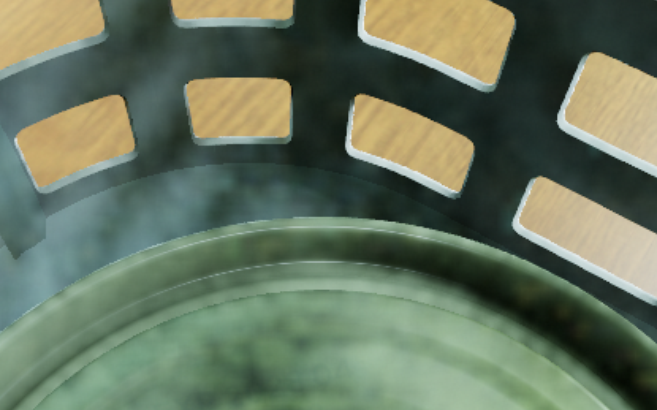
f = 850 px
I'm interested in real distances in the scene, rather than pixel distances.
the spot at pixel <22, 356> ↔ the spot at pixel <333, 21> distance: 6.7 cm.
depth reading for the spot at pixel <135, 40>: 12.3 cm.
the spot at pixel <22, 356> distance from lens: 7.4 cm.
